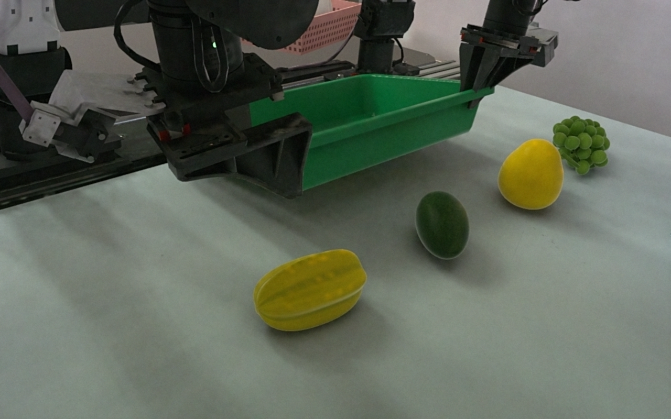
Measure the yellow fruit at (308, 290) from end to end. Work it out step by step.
True span: about 10.1 cm
Endpoints: (255, 310), (364, 271)
Span in the image = sqrt((364 - 255)^2 + (310 - 271)^2) = 116 px
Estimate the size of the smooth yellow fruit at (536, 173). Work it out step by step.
True span: about 8.2 cm
Endpoints: (509, 201), (558, 151)
Span in the image = sqrt((558 - 509)^2 + (201 - 151)^2) = 70 px
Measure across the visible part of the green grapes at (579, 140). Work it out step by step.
True span: about 7.9 cm
Endpoints: (570, 118), (592, 168)
Span in the image = sqrt((592 - 570)^2 + (168 - 118)^2) = 55 px
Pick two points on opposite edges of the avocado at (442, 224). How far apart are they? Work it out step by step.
True span: about 5.5 cm
Endpoints: (415, 224), (469, 224)
Span in the image = 469 - 415 = 54 px
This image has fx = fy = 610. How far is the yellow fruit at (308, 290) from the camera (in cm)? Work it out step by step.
Depth = focal length * true span / span in the image = 610 * 10.1 / 116 = 53.1 cm
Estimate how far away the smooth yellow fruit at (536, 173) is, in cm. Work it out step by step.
Depth = focal length * true span / span in the image = 610 * 8.2 / 70 = 71.5 cm
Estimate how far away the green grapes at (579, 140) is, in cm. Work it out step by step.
Depth = focal length * true span / span in the image = 610 * 7.9 / 55 = 87.6 cm
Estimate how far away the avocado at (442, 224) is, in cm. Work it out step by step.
Depth = focal length * true span / span in the image = 610 * 5.5 / 54 = 62.1 cm
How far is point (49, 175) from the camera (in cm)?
72.1
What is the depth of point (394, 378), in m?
0.48
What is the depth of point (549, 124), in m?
1.03
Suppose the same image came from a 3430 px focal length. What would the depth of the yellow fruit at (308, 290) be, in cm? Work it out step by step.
Depth = focal length * true span / span in the image = 3430 * 10.1 / 116 = 298.6 cm
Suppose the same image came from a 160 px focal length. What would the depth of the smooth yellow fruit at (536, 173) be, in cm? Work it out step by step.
Depth = focal length * true span / span in the image = 160 * 8.2 / 70 = 18.7 cm
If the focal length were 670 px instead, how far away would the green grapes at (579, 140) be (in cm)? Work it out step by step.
Depth = focal length * true span / span in the image = 670 * 7.9 / 55 = 96.2 cm
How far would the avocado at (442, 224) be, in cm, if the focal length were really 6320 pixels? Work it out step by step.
Depth = focal length * true span / span in the image = 6320 * 5.5 / 54 = 643.7 cm
